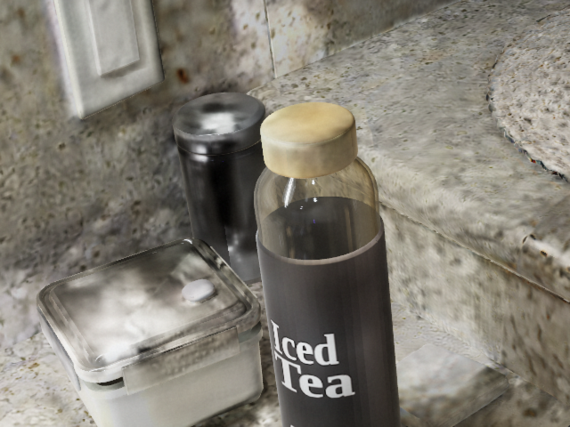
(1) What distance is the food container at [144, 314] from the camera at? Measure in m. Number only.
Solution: 0.855
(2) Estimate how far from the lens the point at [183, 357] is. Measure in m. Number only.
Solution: 0.829
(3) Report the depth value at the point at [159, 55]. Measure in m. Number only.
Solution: 0.952
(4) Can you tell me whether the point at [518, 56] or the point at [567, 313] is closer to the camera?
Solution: point at [567, 313]
